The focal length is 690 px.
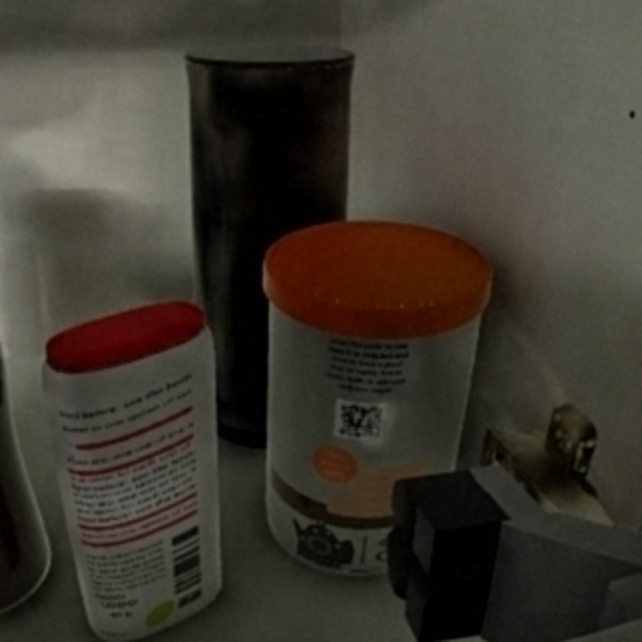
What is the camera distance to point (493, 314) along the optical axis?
237 millimetres

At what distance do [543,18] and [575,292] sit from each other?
0.08 m

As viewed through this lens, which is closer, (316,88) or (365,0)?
(316,88)

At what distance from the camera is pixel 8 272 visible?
34.6 centimetres

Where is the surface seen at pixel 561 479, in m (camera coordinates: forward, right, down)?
(0.195, 0.071, 0.049)

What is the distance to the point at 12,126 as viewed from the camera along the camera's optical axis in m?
0.31

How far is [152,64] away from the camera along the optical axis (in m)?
0.32

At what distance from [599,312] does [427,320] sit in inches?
1.94

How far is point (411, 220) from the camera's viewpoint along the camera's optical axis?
292mm

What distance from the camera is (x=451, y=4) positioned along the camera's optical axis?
22.8 cm

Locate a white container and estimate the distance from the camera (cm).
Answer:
(102, 427), 17.2 cm

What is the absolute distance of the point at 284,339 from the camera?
0.22 meters

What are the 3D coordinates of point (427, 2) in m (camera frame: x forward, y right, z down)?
(0.244, 0.044, -0.120)

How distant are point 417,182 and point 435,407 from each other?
0.10m

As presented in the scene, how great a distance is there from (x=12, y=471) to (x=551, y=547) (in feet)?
0.61

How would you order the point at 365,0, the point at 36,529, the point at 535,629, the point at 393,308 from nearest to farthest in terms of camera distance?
the point at 535,629 → the point at 393,308 → the point at 36,529 → the point at 365,0

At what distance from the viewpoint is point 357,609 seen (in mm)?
239

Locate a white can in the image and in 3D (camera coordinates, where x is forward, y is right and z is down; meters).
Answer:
(327, 391), at (0.215, 0.002, 0.022)

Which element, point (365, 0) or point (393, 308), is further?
point (365, 0)
